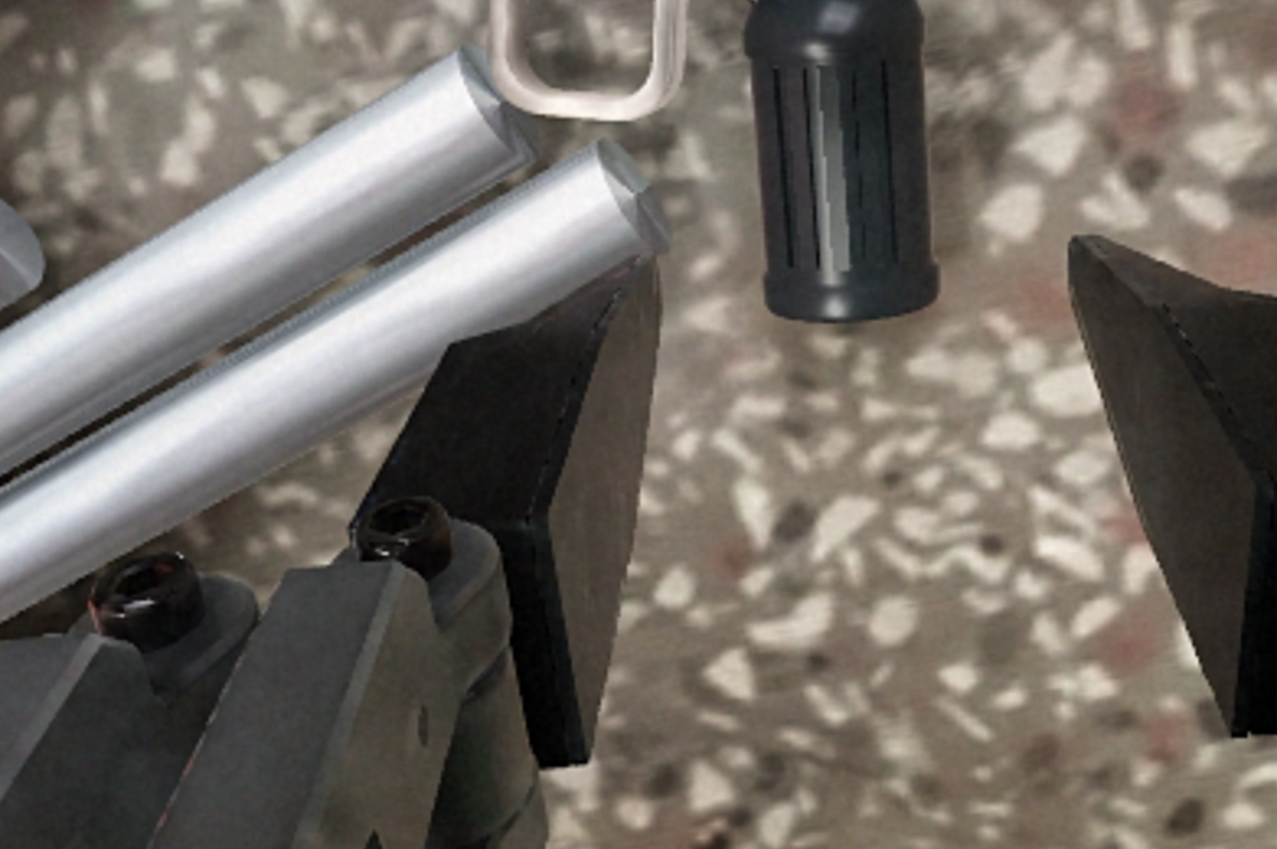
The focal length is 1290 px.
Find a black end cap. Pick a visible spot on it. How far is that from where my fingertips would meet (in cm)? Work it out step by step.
Where the fingertips would meet: at (863, 269), depth ≈ 13.8 cm
Black end cap: at (863, 73), depth ≈ 17.9 cm
Ahead = object depth - fingertip depth = 17.9 - 13.8 = 4.1 cm
Right of the fingertips ≈ 0.1 cm
Down from the fingertips ≈ -2.8 cm
Total distance = √(ahead² + right² + down²) = √(4.1² + 0.1² + (-2.8)²) = 5.0 cm
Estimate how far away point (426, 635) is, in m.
0.065
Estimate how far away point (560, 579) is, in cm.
8.2
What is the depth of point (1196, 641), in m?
0.095
